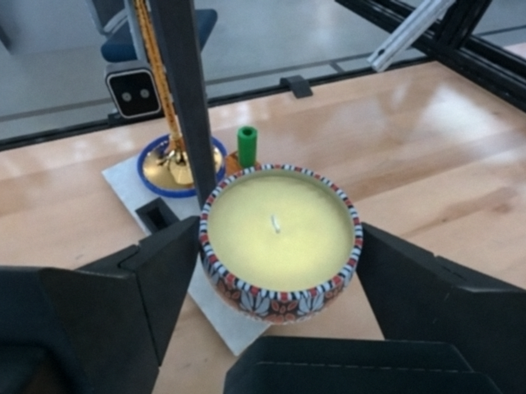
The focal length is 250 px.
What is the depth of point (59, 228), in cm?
20.4
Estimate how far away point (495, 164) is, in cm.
25.1
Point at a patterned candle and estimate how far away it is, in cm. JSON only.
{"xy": [275, 223], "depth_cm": 9.7}
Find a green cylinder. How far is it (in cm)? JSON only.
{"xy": [249, 142], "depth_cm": 16.3}
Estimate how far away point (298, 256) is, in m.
0.091
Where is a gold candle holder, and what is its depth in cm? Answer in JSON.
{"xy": [176, 177], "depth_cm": 20.1}
